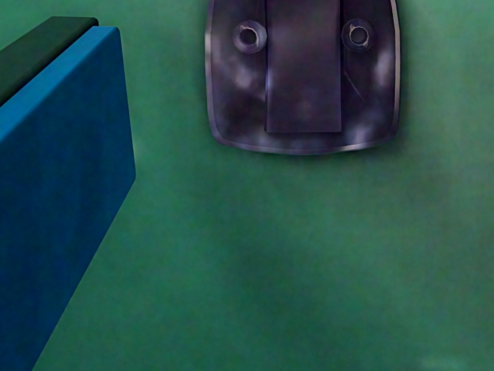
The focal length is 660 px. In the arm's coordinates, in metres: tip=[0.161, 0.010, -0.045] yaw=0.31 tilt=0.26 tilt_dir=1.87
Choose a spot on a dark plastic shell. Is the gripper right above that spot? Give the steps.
Dark plastic shell: pixel (320, 52)
Spot straight below the gripper: (324, 82)
Offset right in the image ≈ 0.000 m
Offset up in the image ≈ 0.005 m
Image right, in the arm's axes = (cos(yaw), sin(yaw)) = (cos(0.31), sin(0.31)) = (0.952, 0.305)
Image up, in the arm's axes = (-sin(yaw), cos(yaw)) = (-0.305, 0.952)
Move = offset right * image right + offset up * image up = 0.000 * (0.952, 0.305) + 0.005 * (-0.305, 0.952) = (-0.002, 0.005) m
New position = tip + move = (0.161, 0.010) + (-0.002, 0.005) = (0.159, 0.015) m
Distance to move = sqrt((-0.002)^2 + 0.005^2) = 0.005 m
Lined up (within 0.02 m)? 0.005 < 0.02, so yes
